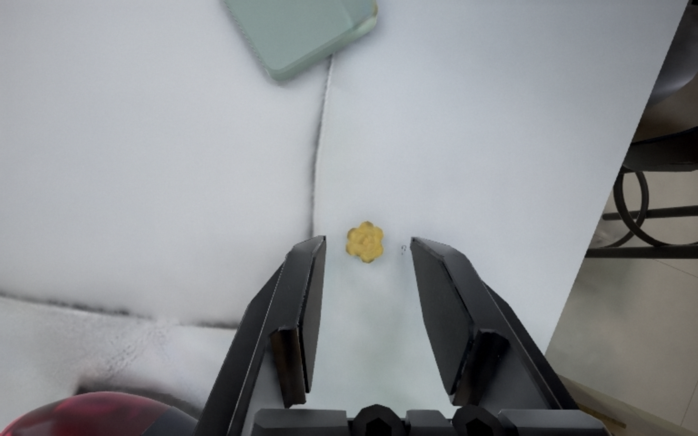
Input: As seen in the photo, which lies farther from the camera: the surface at (644,118) or the black stool located at (662,252)?
Output: the black stool located at (662,252)
Input: Is it the case that the surface at (286,65) lies farther from the camera than the surface at (559,407)? True or false?
Output: true
Input: What's the camera depth reading for the surface at (54,422)? (Unit: millimeters)
Output: around 90 mm
